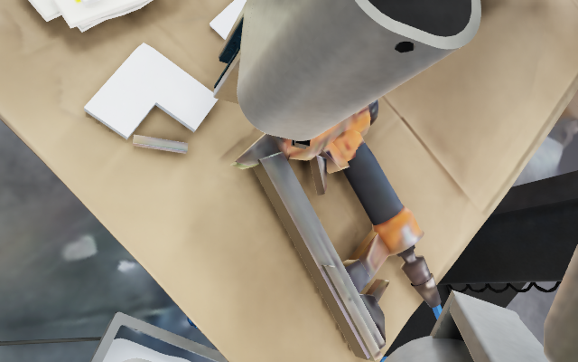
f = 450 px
[request] From this vantage point, how far off is the spot at pixel x=239, y=290?
[reply] 365 millimeters
[request] From the camera's point of view, is the spot at pixel x=371, y=309 or the grey waste bin seen at x=131, y=324 farther away?
[reply] The grey waste bin seen at x=131, y=324
[request] Checking: how far is the spot at pixel x=228, y=47 from my camera right now?
[reply] 289 millimeters
[request] How far away does the spot at pixel x=534, y=39 sit from the point where this was shot?
[reply] 598 millimeters
[request] depth from camera for the spot at pixel x=567, y=12
[reply] 646 millimeters
